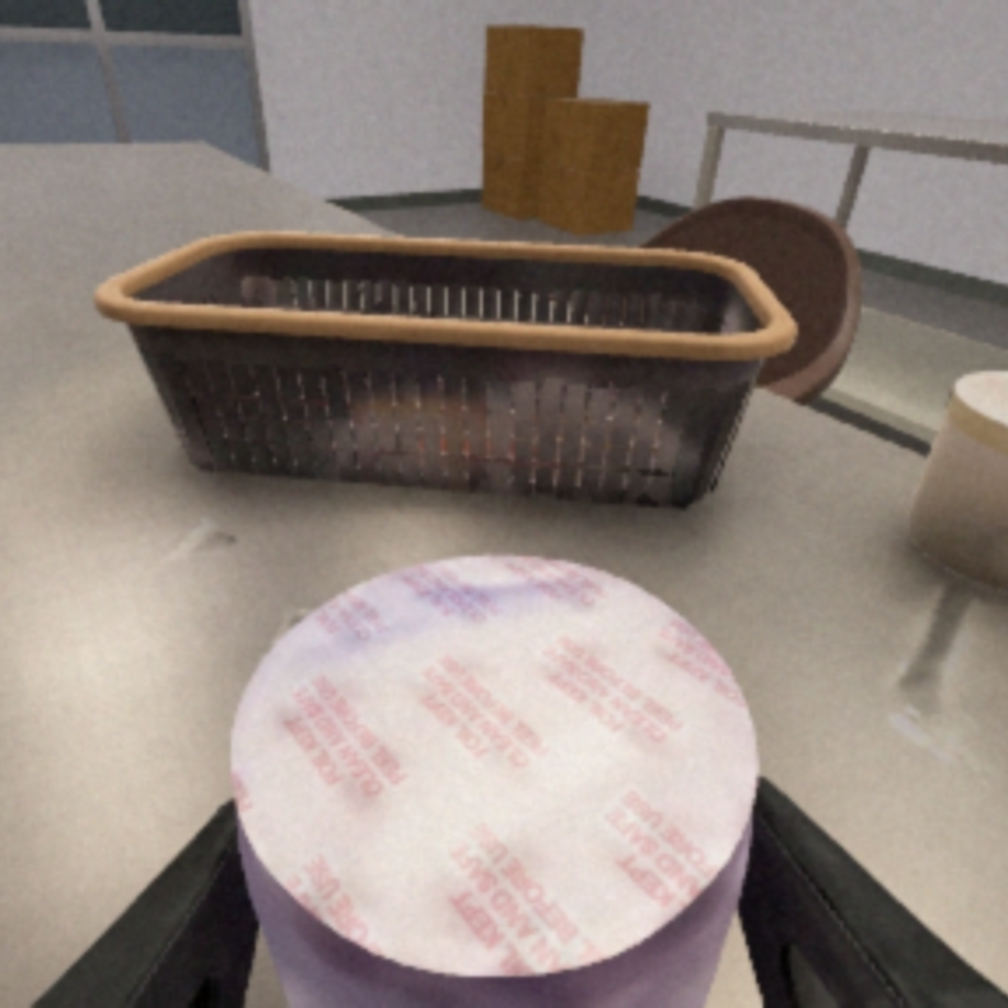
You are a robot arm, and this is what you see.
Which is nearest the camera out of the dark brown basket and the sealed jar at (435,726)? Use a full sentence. Depth-wise, of the dark brown basket and the sealed jar at (435,726), the nearer is the sealed jar.
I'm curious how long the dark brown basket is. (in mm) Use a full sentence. End to end, the dark brown basket spans about 239 millimetres.
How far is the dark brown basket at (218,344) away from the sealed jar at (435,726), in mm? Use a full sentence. The vector from the dark brown basket at (218,344) to the sealed jar at (435,726) has a length of 225 millimetres.
